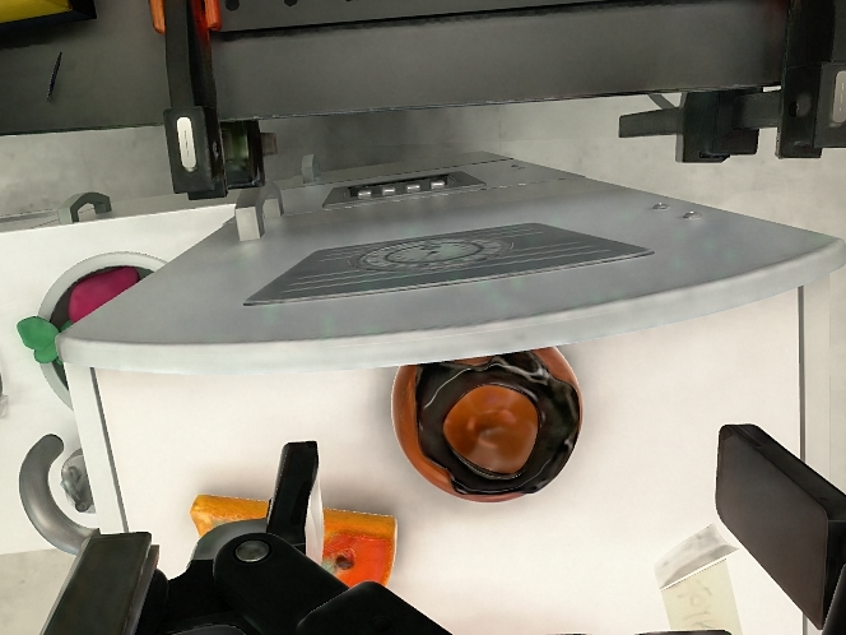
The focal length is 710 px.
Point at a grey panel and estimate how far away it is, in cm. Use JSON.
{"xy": [534, 232], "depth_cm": 29.2}
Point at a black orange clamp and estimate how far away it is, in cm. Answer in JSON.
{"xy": [194, 161], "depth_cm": 28.7}
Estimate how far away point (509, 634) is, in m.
0.259
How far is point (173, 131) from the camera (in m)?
0.286
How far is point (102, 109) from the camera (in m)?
0.327
